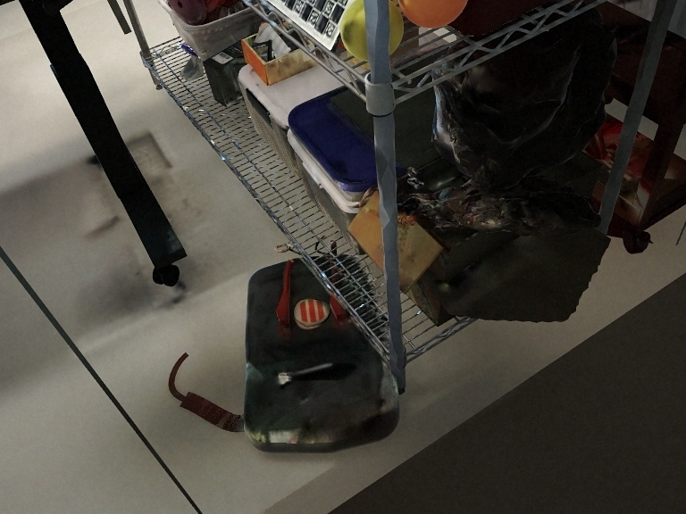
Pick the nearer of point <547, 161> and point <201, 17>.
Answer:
It's point <547, 161>.
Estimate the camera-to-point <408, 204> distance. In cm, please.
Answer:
It's about 109.7 centimetres away.
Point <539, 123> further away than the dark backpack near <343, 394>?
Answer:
No
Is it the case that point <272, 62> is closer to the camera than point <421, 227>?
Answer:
No
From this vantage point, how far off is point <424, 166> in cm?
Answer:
The depth is 119.1 centimetres.
